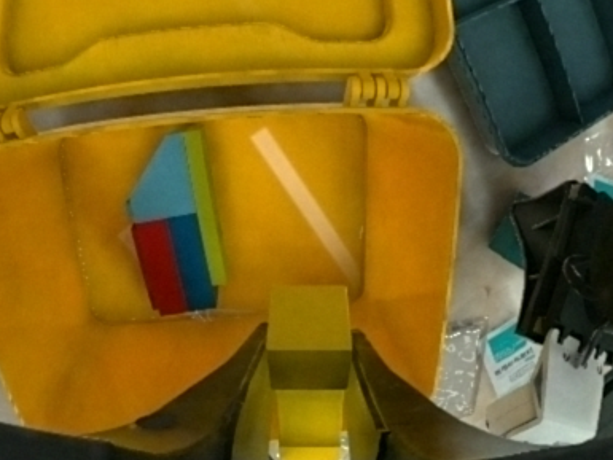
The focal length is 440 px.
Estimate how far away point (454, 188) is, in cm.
17.4
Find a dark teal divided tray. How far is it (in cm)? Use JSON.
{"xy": [548, 62], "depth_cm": 27.4}
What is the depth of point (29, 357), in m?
0.197
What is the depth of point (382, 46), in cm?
17.0
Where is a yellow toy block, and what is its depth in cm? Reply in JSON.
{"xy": [309, 397], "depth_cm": 14.5}
